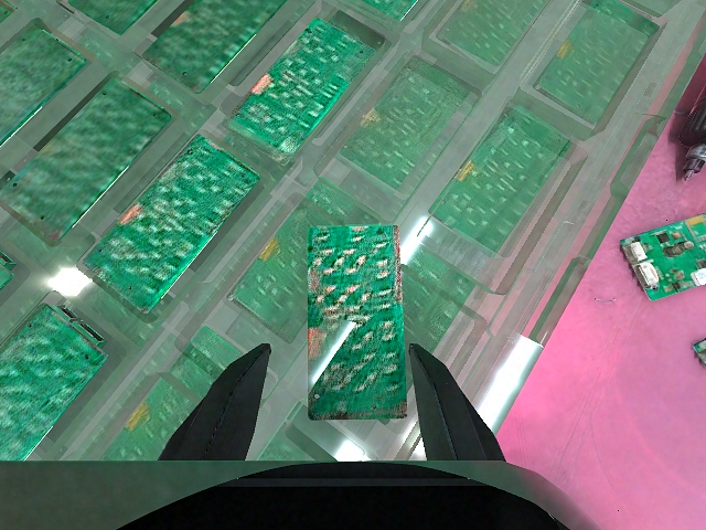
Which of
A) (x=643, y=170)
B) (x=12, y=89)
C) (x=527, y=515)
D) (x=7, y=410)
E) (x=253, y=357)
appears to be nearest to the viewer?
(x=527, y=515)

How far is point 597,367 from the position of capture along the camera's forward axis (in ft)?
0.597

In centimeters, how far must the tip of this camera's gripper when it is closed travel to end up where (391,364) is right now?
3.0

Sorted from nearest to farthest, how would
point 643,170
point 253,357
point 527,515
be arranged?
point 527,515
point 253,357
point 643,170

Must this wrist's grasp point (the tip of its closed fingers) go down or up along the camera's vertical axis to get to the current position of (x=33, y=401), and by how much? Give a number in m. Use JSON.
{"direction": "down", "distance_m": 0.030}

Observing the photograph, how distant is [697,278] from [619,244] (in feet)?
0.179

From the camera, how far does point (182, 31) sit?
166 mm

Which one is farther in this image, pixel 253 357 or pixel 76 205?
pixel 76 205

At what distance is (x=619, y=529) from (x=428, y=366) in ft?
0.671

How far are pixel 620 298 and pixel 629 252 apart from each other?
3.5cm

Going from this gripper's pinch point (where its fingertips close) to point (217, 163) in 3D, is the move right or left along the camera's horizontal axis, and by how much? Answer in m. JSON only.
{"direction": "left", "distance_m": 0.071}

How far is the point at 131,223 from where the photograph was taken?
0.143m

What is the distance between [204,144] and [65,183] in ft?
0.262

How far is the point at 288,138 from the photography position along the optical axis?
0.152 metres

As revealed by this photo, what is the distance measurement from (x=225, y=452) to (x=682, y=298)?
0.299m

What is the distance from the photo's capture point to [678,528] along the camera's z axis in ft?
0.540

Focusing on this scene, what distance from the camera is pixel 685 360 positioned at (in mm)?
182

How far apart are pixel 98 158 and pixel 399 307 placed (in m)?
0.189

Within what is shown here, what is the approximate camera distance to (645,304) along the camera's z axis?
189mm

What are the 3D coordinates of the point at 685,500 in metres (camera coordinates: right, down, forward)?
(0.212, 0.150, 0.167)

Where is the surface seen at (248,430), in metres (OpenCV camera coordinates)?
(-0.036, 0.057, 0.091)

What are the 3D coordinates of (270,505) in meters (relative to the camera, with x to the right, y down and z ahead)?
(-0.004, 0.013, 0.014)

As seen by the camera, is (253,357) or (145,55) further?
(145,55)

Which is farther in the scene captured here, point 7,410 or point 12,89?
point 12,89

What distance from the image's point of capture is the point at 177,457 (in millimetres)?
65

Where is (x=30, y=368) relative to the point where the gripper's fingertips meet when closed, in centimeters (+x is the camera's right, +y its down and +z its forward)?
(-15.3, 1.5, 1.5)

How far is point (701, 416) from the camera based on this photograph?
17.6 cm
